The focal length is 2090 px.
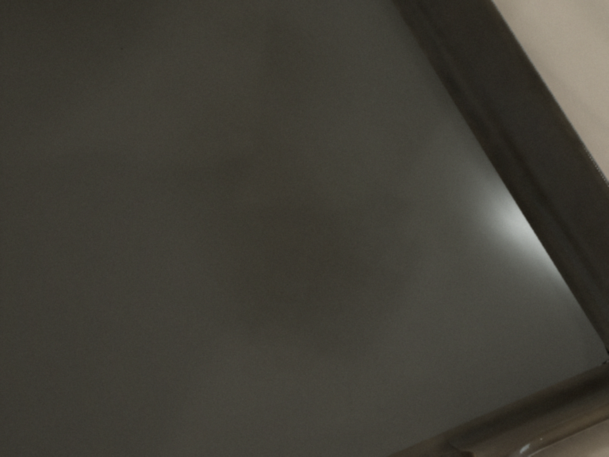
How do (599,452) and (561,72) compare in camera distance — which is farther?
(561,72)

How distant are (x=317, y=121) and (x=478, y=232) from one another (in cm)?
7.4

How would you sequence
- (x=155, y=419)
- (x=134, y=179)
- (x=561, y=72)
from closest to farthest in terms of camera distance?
1. (x=155, y=419)
2. (x=134, y=179)
3. (x=561, y=72)

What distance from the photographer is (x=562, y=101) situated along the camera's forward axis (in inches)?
33.13

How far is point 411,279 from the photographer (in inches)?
30.29

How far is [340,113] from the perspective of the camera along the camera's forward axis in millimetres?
799

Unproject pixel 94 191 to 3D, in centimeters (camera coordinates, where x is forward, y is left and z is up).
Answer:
(75.0, 7.5, 1.3)

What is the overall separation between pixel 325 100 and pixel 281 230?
64 mm

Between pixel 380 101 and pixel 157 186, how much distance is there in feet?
0.336

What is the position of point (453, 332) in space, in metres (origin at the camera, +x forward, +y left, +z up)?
(0.763, -0.054, -0.038)

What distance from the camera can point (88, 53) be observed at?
780 mm

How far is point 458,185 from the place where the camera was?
799mm

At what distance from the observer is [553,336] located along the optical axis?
0.776 meters

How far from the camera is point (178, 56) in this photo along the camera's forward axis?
2.595ft

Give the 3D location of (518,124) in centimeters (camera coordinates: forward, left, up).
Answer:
(80.9, -8.3, 4.0)

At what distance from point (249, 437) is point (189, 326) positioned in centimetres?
4.6

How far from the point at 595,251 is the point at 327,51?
5.11 inches

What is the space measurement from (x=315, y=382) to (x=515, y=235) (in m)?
0.110

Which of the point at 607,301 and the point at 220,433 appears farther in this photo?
the point at 607,301

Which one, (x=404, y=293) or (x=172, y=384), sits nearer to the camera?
(x=172, y=384)

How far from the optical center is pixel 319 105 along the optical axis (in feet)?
2.619

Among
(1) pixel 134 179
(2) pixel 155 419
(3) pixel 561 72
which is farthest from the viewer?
(3) pixel 561 72

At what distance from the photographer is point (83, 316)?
72.3 centimetres
